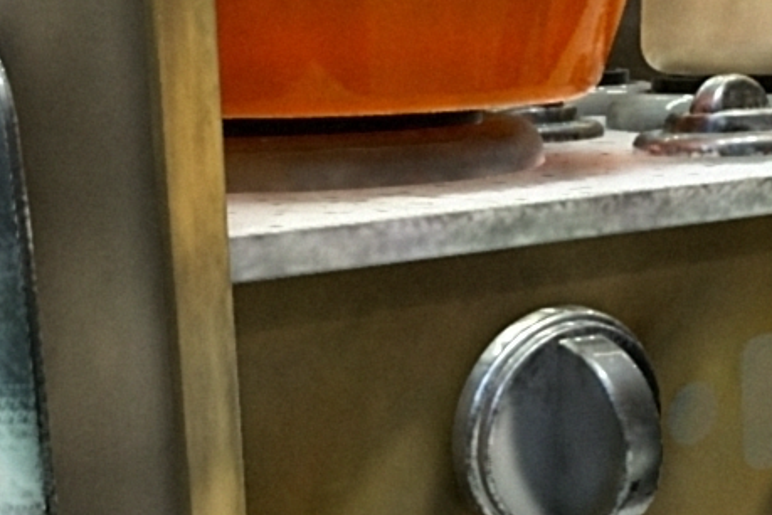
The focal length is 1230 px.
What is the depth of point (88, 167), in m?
0.225
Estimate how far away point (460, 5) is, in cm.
26.6
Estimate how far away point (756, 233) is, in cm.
30.3
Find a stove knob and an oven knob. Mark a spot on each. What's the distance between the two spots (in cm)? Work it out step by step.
Stove knob: pixel (752, 110), depth ≈ 33.4 cm
Oven knob: pixel (602, 394), depth ≈ 25.6 cm
Gap across the image ≈ 9.8 cm
Depth gap = 33.4 - 25.6 = 7.8 cm
Total distance = √(gap across the image² + depth gap²) = √(9.8² + 7.8²) = 12.5 cm
